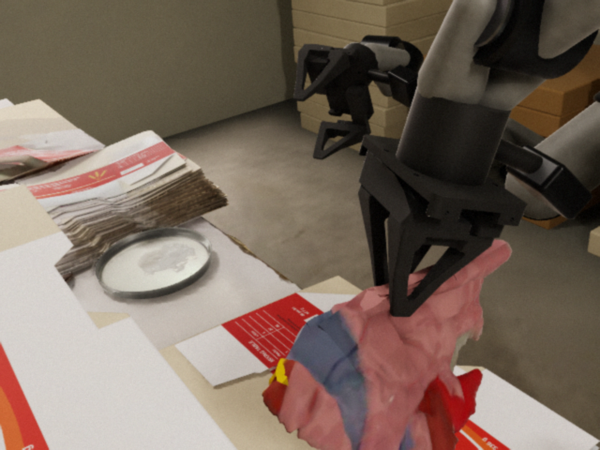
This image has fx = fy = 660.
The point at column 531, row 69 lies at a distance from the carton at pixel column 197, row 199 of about 65.5 centimeters.
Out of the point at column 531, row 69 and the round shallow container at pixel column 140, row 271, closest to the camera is the point at column 531, row 69.
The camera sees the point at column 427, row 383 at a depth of 44.5 centimeters.
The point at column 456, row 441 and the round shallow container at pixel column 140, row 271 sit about 49.9 centimeters from each other.
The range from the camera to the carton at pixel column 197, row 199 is 94.0 centimeters.
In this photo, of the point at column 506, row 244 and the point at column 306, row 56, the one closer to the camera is the point at column 506, row 244.
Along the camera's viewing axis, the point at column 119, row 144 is 112.8 centimeters out.
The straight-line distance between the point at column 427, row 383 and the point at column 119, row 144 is 82.5 centimeters.
